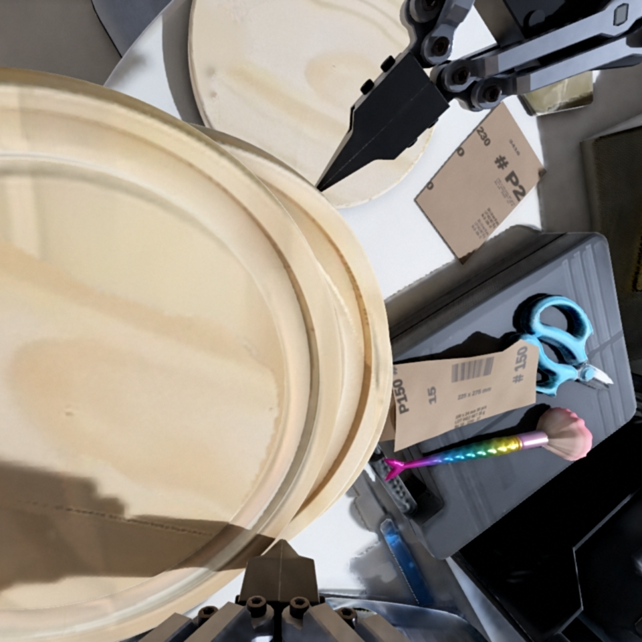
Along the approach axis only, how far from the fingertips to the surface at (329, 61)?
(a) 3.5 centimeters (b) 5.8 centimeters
b

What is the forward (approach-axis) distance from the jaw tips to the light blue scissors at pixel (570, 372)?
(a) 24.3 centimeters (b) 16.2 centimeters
b

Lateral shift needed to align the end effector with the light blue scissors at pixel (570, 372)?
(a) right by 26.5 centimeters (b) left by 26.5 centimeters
a

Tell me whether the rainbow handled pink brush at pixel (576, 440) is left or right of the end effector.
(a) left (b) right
b

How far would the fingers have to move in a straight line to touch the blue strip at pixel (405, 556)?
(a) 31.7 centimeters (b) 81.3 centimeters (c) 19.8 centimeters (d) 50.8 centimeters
a

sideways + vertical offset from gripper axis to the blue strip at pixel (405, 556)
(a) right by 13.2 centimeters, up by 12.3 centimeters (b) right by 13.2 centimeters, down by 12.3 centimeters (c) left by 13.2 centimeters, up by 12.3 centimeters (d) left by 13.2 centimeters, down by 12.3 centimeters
b

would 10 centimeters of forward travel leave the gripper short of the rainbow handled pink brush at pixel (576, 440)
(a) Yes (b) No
a

